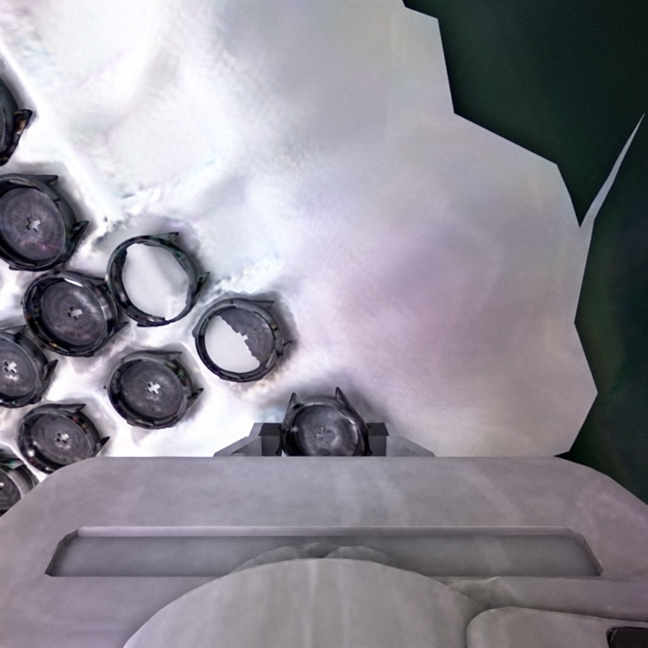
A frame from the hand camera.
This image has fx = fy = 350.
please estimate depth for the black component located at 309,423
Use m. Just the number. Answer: 0.184
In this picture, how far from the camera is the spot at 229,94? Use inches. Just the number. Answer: 6.0
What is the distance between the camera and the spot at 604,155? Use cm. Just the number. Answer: 17.2
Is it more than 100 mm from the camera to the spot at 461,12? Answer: yes
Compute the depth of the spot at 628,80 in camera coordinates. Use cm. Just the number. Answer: 16.4
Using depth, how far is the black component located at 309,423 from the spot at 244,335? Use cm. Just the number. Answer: 5.9
